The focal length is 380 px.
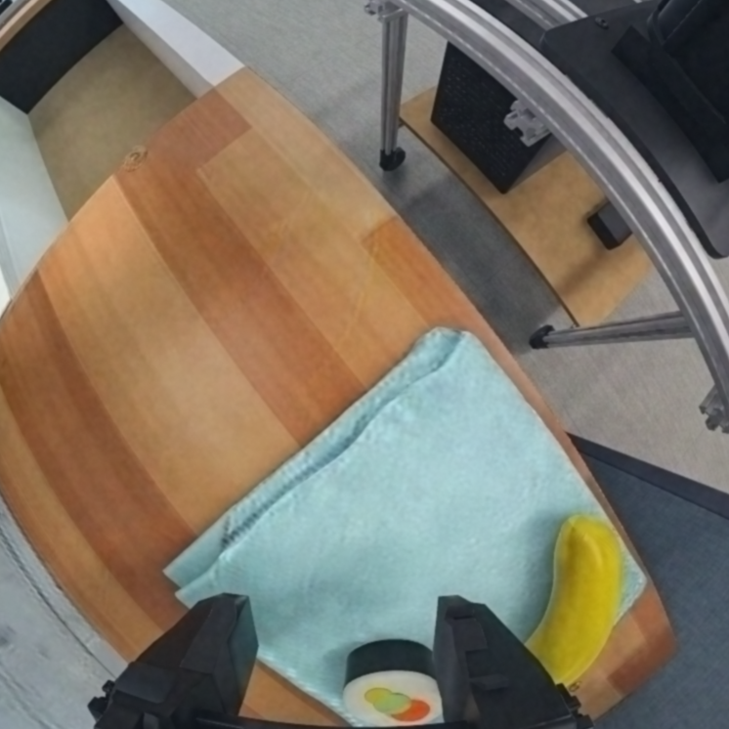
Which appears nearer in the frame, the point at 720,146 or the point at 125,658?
the point at 720,146

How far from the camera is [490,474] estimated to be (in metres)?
0.12

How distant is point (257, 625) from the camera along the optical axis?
0.12m

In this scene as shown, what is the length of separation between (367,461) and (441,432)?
25mm

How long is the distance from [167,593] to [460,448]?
0.14 metres

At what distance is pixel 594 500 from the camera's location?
0.12 metres

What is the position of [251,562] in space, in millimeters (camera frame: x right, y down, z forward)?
(-40, 69, 117)

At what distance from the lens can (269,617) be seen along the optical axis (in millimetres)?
118

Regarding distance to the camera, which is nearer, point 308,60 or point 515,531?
point 515,531

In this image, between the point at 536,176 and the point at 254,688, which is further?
the point at 536,176

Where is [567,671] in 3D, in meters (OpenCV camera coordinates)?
(0.070, 0.107, 0.088)

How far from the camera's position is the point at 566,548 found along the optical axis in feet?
0.32

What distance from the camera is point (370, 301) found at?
0.13 meters

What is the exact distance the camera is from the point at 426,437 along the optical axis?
0.12 metres

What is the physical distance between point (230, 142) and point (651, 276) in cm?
84.6

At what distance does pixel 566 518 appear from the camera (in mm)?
114

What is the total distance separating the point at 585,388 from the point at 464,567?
0.66 meters

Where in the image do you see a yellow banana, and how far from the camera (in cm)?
[594, 614], 8.8 cm
